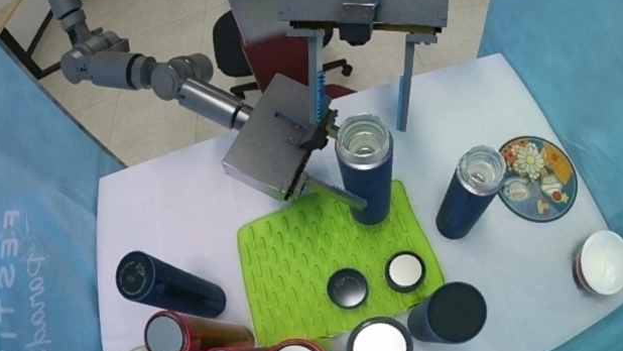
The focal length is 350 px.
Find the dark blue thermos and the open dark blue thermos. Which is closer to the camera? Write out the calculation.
Dark blue thermos: at (373, 179), depth ≈ 37.8 cm
Open dark blue thermos: at (481, 172), depth ≈ 42.8 cm
Comparison: 37.8 < 42.8
Closer to the camera: dark blue thermos
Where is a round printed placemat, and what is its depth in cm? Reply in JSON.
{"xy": [529, 190], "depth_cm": 56.6}
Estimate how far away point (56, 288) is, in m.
0.45
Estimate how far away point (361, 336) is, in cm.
29.5
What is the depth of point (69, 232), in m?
0.53
